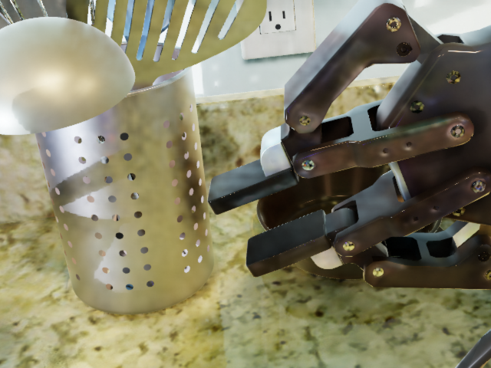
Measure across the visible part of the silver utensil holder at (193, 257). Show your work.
True span: about 12.4 cm
Edge pixels: (55, 217), (204, 181)
Span in the image = sqrt((204 - 55)^2 + (217 - 181)^2) = 153 px
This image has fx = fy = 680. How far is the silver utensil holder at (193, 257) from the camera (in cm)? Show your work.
Distance = focal length * true span / span in the image = 680 * 12.4 / 153 = 55.1 cm
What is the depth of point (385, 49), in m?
0.241
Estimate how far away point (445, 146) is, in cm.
25.5
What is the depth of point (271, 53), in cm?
62.8
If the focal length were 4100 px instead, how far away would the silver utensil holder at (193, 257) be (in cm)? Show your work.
Distance = focal length * true span / span in the image = 4100 * 12.4 / 153 = 332.3 cm
